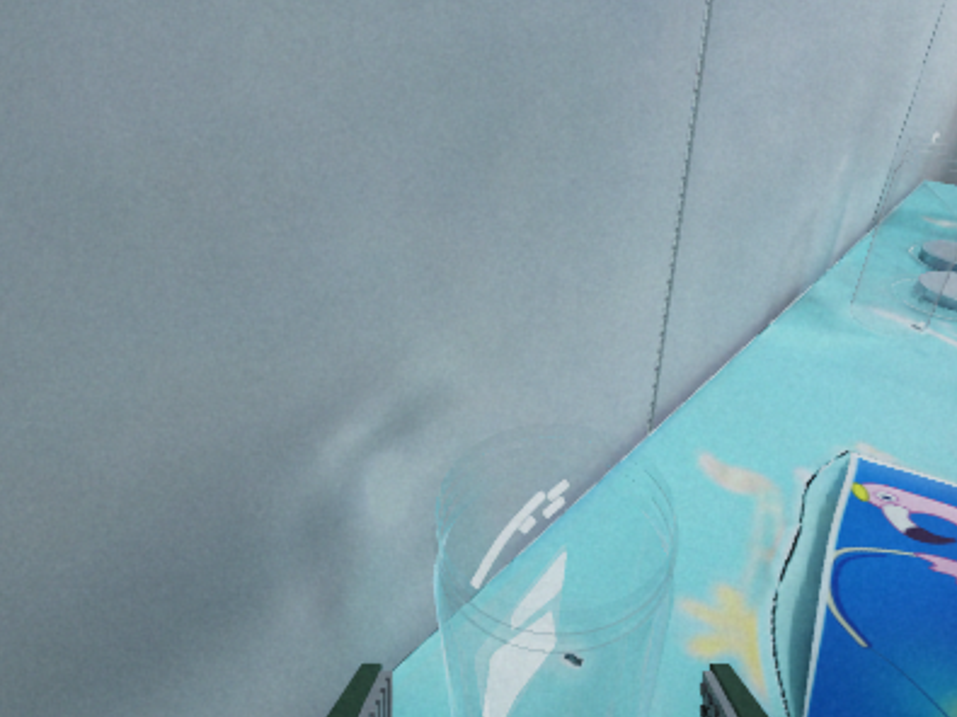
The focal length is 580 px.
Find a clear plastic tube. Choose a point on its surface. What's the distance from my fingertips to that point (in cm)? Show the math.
Where the fingertips would meet: at (545, 698), depth ≈ 14.1 cm
Clear plastic tube: at (519, 628), depth ≈ 9.1 cm
Ahead = object depth - fingertip depth = 9.1 - 14.1 = -5.0 cm
Right of the fingertips ≈ -0.5 cm
Down from the fingertips ≈ -4.1 cm
Total distance = sqrt(ahead^2 + right^2 + down^2) = sqrt((-5.0)^2 + (-0.5)^2 + (-4.1)^2) = 6.5 cm
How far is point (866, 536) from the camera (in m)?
0.231
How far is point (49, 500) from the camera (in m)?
0.103
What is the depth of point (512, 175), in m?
0.161
